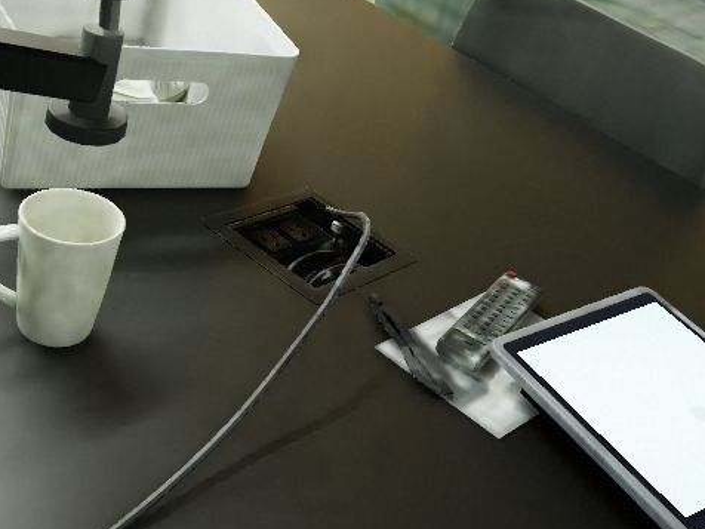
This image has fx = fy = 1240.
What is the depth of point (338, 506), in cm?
92.3
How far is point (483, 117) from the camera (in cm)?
164.8
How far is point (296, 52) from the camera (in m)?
1.24
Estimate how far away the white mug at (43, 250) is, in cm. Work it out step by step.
True size: about 11.7 cm
Edges: (18, 327), (65, 188)
Size in the image = sqrt((65 - 18)^2 + (327 - 188)^2) = 147 px
Distance = focal length * true size / size in the image = 1240 * 11.7 / 147 = 98.7 cm
